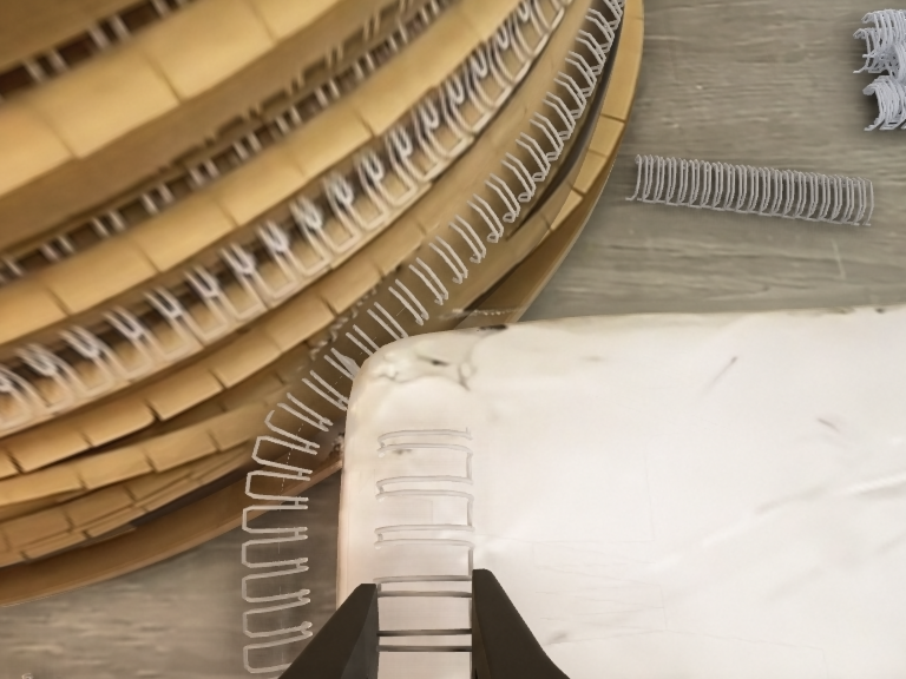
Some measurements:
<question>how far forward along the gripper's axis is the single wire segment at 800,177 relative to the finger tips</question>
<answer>Around 16.3 cm</answer>
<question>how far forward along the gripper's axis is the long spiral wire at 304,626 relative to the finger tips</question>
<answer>Around 4.9 cm</answer>
